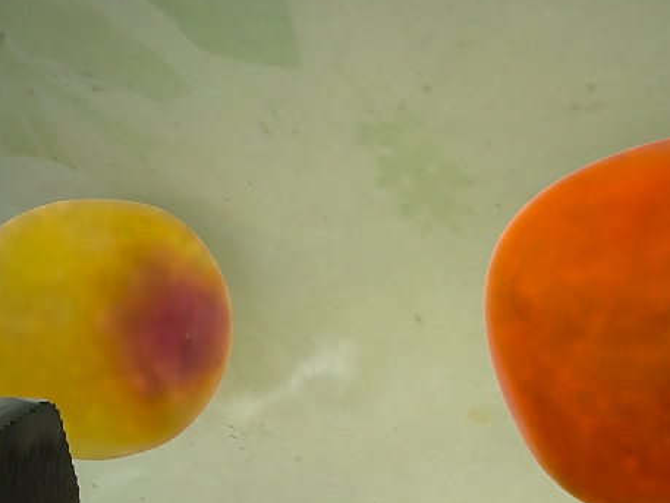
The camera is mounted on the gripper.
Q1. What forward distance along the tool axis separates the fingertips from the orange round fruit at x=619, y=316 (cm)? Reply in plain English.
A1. Close to 6.3 centimetres.

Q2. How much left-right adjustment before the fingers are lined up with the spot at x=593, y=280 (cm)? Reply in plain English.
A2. Best guess: 2.1 centimetres to the right.

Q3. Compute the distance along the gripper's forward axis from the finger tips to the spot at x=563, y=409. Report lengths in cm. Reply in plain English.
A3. About 6.0 centimetres.

